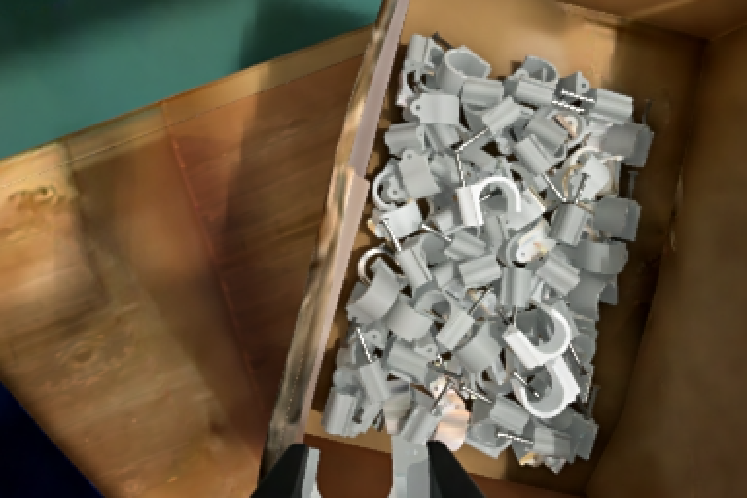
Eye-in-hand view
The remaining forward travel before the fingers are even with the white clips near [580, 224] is 0.13 metres.
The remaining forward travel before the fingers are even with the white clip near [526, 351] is 0.10 metres.
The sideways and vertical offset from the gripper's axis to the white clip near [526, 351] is 0.06 metres right and 0.04 metres down.
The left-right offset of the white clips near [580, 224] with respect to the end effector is 0.09 metres right.
